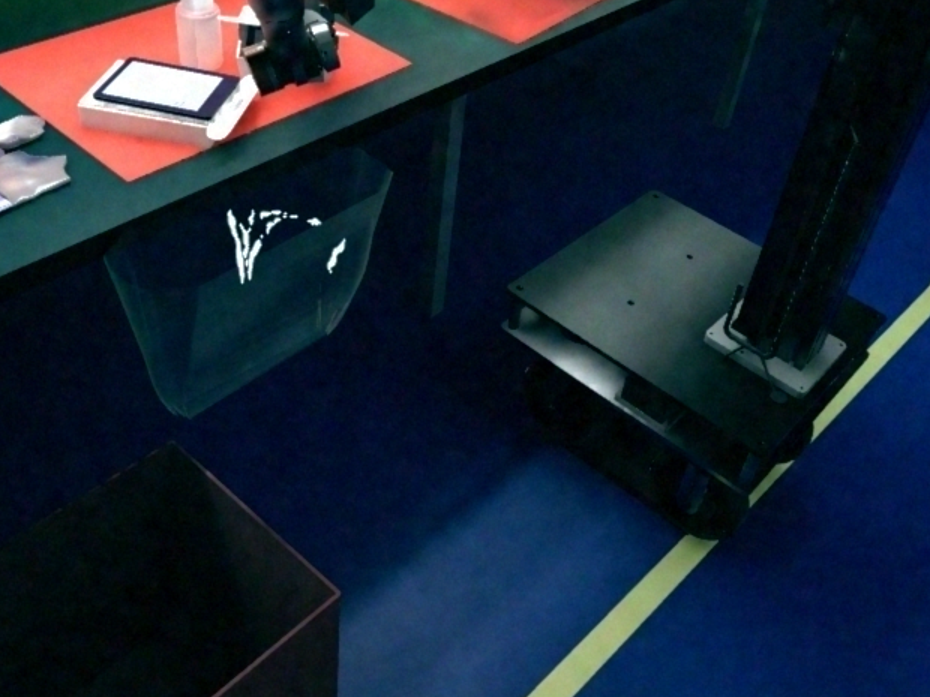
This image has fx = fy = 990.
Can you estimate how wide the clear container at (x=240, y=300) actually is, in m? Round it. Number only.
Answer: 0.3
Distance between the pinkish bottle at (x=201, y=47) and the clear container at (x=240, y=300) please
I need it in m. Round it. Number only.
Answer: 0.4
